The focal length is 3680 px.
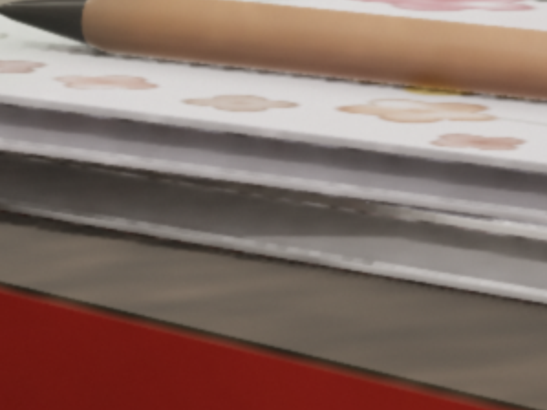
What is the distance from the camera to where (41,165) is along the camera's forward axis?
47.3 centimetres

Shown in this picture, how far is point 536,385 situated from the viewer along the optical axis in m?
0.386

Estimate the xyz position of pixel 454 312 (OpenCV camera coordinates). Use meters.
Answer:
(0.021, 0.012, 0.422)

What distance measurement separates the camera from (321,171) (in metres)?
0.444

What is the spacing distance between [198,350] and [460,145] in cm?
4.7

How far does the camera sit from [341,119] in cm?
45.2

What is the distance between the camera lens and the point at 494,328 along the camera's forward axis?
1.358ft

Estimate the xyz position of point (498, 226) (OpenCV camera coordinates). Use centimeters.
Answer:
(2.6, 0.2, 42.9)

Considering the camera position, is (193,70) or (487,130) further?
(193,70)

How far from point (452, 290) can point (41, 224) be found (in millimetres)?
61

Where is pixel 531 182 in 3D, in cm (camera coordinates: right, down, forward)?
(3.0, -0.3, 42.9)

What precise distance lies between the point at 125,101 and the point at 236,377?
67 mm

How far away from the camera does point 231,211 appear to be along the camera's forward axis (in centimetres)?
45.6

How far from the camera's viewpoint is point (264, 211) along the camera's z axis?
453 millimetres

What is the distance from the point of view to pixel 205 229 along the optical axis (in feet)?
1.504

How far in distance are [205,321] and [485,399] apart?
0.045 m

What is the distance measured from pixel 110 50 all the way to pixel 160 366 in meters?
0.098

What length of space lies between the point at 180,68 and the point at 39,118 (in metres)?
0.033

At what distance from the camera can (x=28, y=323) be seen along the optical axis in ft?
1.401
